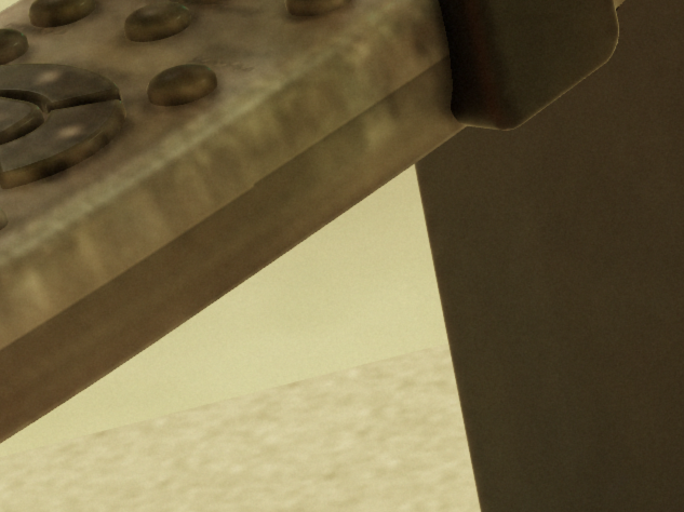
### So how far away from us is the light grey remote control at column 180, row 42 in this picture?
413 millimeters

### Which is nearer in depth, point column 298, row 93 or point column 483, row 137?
point column 298, row 93

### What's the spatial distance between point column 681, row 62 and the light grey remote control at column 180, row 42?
542 millimeters

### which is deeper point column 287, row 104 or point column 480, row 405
point column 480, row 405

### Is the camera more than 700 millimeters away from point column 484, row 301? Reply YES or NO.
YES

